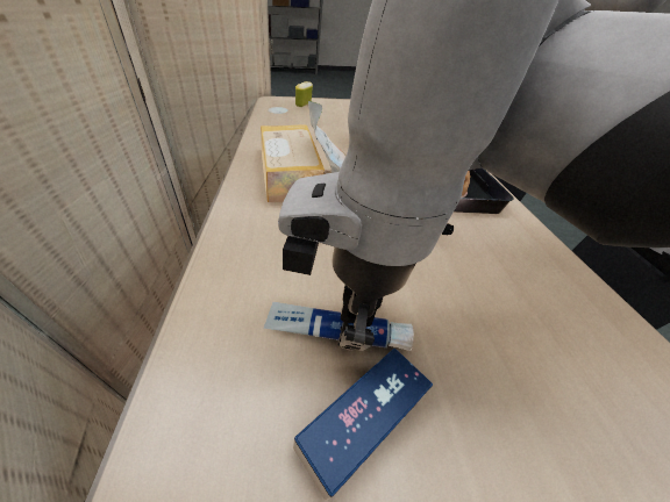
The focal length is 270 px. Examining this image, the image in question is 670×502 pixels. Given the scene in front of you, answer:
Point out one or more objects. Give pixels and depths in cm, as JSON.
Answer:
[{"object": "dark blue toothpaste box", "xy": [328, 456], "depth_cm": 22.8}]

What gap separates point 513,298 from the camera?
0.460m

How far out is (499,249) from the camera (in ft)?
1.790

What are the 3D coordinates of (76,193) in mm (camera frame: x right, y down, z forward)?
(-508, -112, 438)

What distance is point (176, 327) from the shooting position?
1.060 feet

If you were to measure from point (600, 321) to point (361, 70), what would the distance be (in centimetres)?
50.7

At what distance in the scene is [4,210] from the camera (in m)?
0.329

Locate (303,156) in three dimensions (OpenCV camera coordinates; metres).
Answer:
(-0.079, -0.202, 0.562)

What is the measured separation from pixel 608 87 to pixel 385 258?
13.4cm

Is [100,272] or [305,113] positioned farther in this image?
[305,113]

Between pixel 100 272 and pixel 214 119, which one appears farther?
pixel 214 119

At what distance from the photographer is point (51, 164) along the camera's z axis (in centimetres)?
38.7

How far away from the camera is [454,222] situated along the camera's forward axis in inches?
23.28

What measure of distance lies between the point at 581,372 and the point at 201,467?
0.449m

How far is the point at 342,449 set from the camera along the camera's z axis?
0.234 meters

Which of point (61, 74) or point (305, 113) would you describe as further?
point (305, 113)

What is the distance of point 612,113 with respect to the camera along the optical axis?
5.65 inches

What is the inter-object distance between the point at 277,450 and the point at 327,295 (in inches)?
7.89
